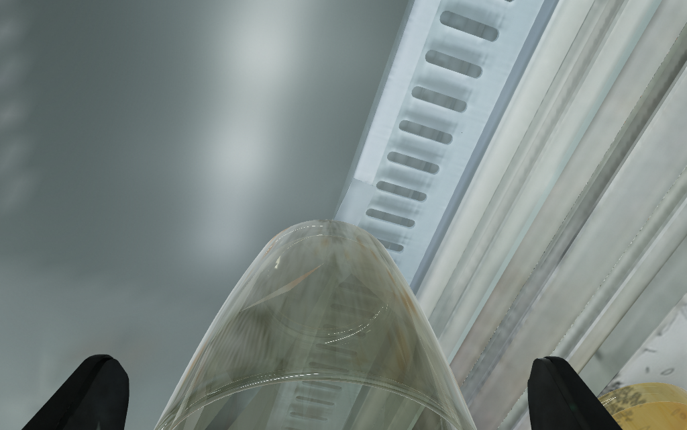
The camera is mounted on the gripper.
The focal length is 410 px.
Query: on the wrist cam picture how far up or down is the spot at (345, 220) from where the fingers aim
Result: 14 mm up
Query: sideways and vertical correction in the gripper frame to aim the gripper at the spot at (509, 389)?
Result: 80 mm to the right; 77 mm down
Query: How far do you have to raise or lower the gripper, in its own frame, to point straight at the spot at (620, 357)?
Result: 61 mm down
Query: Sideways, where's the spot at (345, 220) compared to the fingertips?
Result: 3 mm to the right
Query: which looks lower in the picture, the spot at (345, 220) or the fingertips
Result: the fingertips
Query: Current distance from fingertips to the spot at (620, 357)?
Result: about 159 mm
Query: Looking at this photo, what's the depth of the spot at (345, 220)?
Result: about 147 mm
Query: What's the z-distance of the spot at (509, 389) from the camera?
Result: about 192 mm
